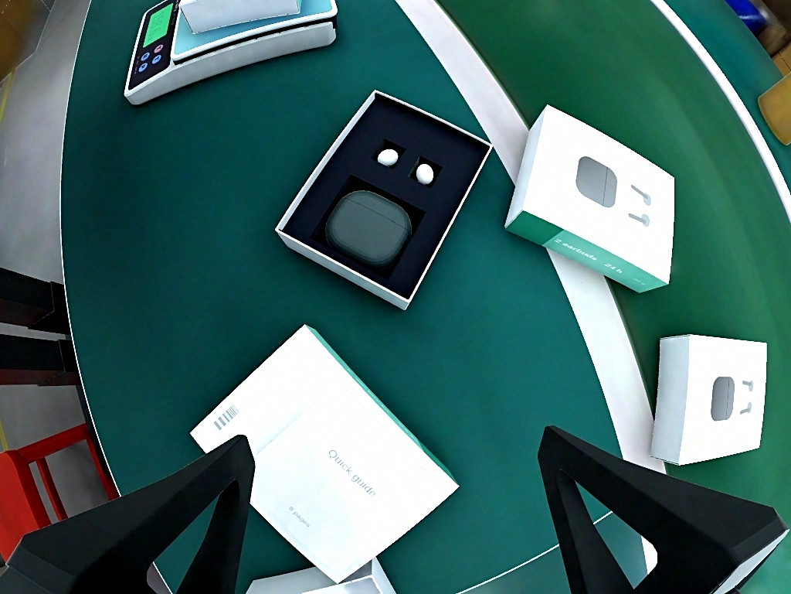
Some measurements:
Before approaching the digital scale at (164, 28), the arm must first move 22.2 centimeters left and 24.3 centimeters up.
Measured against the claw, the white leaflet at (335, 500) lies left.
Measured from the fingertips in the gripper frame, the point at (402, 262) lies 0.8 centimeters right, 2.3 centimeters up and 13.0 centimeters forward.
